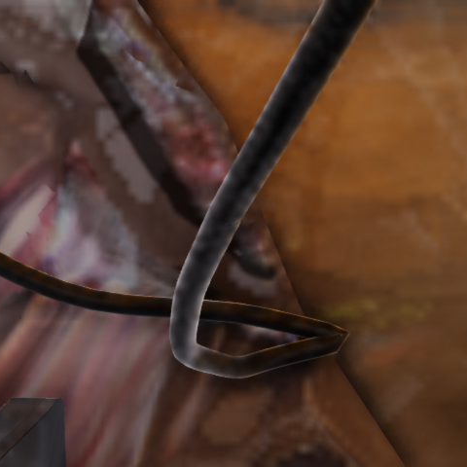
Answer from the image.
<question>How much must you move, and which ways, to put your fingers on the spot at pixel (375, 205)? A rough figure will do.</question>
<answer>Right by 0.00 m, then up by 0.04 m, then forward by 0.01 m.</answer>
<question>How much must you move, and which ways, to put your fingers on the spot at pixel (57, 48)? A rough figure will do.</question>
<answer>Left by 0.05 m, then up by 0.06 m, then forward by 0.01 m.</answer>
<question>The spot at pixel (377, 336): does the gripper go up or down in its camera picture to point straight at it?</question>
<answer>Up.</answer>
